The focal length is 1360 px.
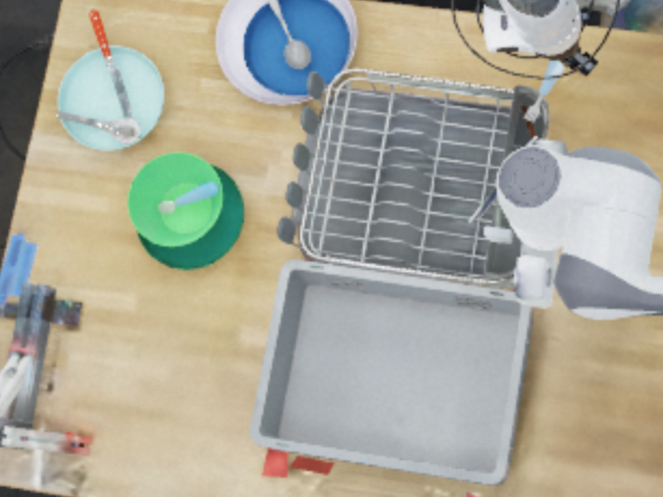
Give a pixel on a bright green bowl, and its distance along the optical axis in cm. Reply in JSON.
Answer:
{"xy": [171, 176], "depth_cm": 230.7}

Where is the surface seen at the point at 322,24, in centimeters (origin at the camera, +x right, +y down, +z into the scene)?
(-1.5, -38.2, 233.5)

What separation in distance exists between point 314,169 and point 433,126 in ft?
0.72

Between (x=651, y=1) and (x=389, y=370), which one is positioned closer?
(x=389, y=370)

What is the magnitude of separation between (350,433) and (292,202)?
0.38 metres

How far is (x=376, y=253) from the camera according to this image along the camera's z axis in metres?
2.21

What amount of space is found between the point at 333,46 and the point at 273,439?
2.236 feet

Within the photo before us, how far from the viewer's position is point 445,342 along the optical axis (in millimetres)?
2190

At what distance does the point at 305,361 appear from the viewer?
2.23 meters

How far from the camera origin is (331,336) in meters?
2.23

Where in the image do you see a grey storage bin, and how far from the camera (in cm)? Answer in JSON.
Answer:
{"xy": [435, 366], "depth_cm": 218.6}

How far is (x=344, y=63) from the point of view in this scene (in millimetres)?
2292

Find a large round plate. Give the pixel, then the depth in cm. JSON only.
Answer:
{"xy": [242, 1], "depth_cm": 237.1}

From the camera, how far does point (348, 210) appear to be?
2.24 m

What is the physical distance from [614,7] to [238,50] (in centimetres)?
79.0

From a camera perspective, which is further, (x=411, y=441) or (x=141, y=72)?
(x=141, y=72)

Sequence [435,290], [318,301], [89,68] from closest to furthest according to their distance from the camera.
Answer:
[435,290] < [318,301] < [89,68]

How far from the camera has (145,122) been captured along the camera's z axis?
236.0 centimetres

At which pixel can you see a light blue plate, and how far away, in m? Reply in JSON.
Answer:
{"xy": [141, 98], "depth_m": 2.370}

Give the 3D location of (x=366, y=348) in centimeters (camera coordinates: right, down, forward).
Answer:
(5.6, 16.3, 221.2)

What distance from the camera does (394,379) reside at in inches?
86.36
